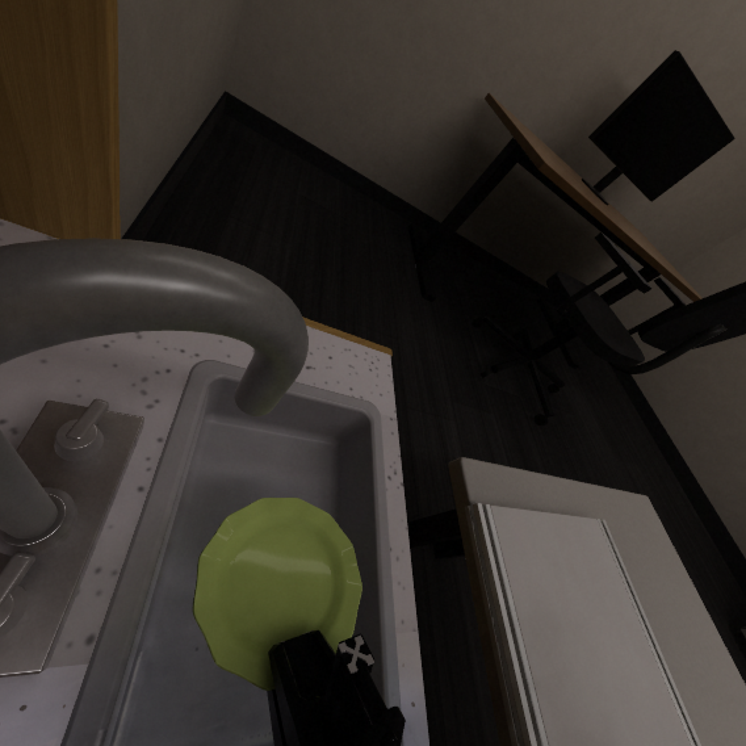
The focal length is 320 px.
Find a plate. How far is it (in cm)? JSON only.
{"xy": [304, 564], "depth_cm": 19.8}
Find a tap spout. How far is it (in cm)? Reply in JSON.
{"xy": [61, 300], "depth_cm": 5.0}
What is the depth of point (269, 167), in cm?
156.1
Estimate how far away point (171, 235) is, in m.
1.04
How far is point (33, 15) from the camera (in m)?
0.16
